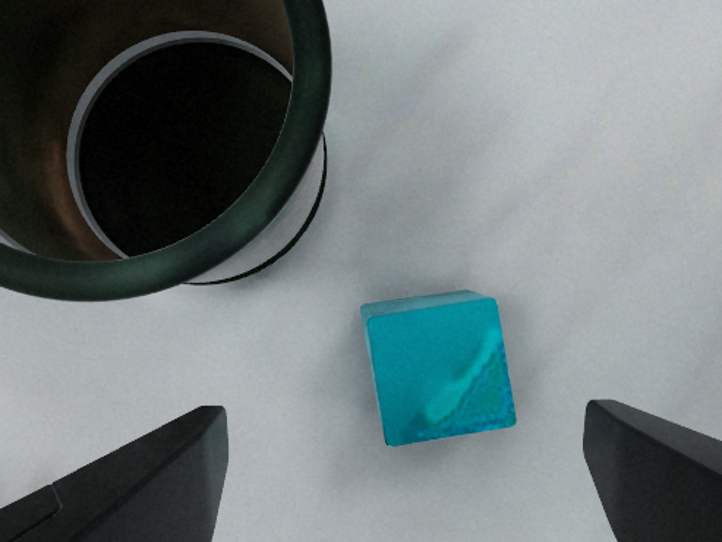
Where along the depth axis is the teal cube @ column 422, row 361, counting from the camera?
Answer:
approximately 7.0 inches
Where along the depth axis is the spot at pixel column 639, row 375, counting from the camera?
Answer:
approximately 8.7 inches
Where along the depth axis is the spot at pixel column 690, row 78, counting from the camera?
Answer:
approximately 8.8 inches
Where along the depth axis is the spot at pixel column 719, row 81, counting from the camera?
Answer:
approximately 8.8 inches
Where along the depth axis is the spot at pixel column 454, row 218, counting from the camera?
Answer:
approximately 8.7 inches
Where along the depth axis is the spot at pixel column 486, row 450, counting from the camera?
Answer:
approximately 8.6 inches
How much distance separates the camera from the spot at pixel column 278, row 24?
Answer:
approximately 6.6 inches
